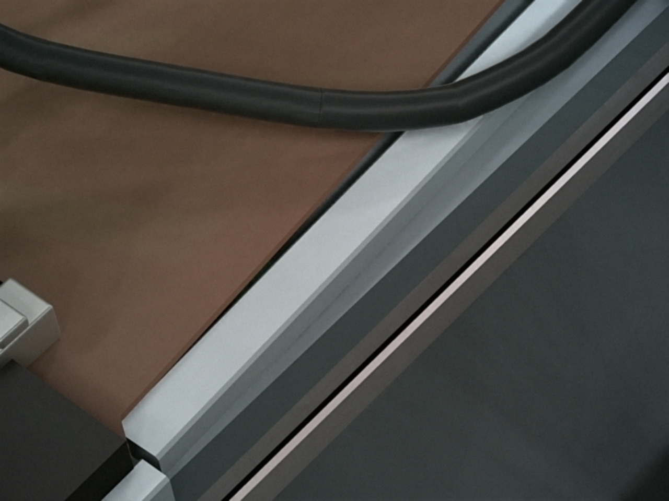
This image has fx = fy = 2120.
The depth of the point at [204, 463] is 53.5 cm.
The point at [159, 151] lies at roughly 57.6 cm from the camera.
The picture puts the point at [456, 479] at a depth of 139.2 cm.
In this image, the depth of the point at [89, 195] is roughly 56.8 cm.
